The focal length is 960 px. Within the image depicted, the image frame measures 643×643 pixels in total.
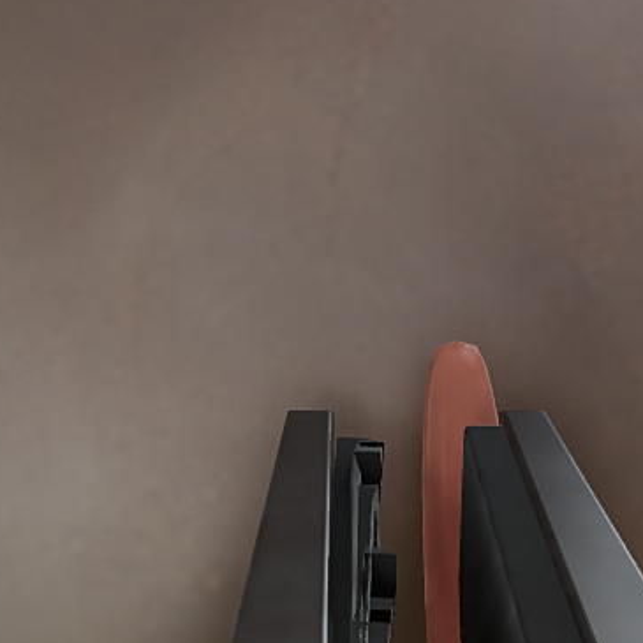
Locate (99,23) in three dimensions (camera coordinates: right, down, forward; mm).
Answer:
(-22, -30, 95)

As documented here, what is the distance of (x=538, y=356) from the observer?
3.50 inches

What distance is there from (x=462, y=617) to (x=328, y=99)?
4.9 cm

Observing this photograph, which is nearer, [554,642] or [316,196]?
[554,642]

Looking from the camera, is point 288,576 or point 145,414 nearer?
point 288,576

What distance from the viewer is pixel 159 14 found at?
0.095 meters

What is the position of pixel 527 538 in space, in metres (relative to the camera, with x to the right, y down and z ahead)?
(0.013, 0.014, 0.063)

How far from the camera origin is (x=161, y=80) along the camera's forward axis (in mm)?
94

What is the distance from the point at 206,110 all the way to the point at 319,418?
0.111 feet

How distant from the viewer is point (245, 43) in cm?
9.4

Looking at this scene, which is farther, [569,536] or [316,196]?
[316,196]

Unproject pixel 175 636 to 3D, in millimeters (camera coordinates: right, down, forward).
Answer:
(-13, 27, 86)

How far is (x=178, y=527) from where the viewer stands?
0.087 metres

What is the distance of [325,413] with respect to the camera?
0.260 feet

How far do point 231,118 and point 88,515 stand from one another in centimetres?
3.9

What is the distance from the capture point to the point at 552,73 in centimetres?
9.3

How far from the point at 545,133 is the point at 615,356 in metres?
0.022

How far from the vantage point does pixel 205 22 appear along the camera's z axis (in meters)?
0.094

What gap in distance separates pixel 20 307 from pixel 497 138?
1.90 inches

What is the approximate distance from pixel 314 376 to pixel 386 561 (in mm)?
31

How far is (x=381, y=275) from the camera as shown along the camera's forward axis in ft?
0.296
